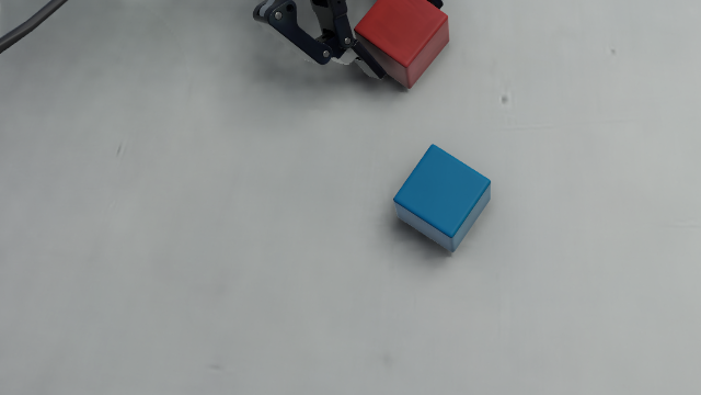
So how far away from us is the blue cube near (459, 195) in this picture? 38.1 inches, roughly.
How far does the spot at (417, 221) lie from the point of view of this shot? I'd say 38.7 inches.
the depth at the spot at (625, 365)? The spot at (625, 365) sits about 38.4 inches away.
